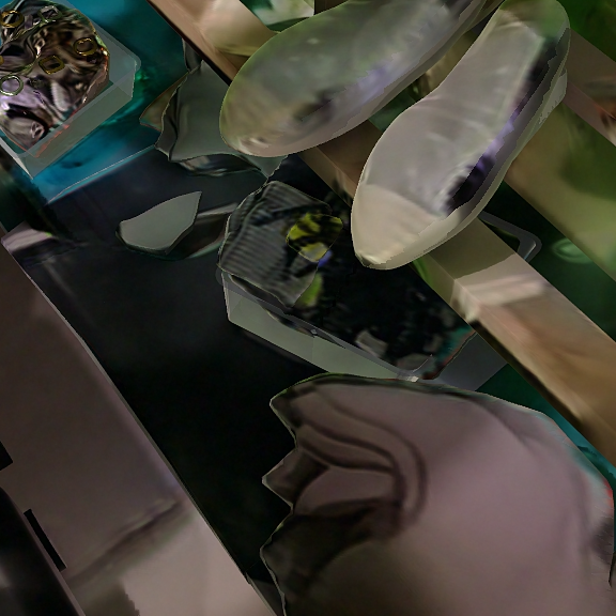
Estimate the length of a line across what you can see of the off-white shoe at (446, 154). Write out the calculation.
True span ≈ 16.5 cm
Opposite edges: (359, 259), (565, 12)
Span in pixels = √((565 - 359)² + (259 - 12)²) = 322 px
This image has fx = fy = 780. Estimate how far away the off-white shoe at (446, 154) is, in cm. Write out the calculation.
Distance from the camera = focal length · true span / span in pixels = 780 · 16.5 / 322 = 40.0 cm
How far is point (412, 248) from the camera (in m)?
0.38
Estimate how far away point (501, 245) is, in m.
0.42
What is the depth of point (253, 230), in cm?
61.3
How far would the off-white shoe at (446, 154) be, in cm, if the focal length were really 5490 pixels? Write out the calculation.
Distance from the camera = focal length · true span / span in pixels = 5490 · 16.5 / 322 = 281.3 cm
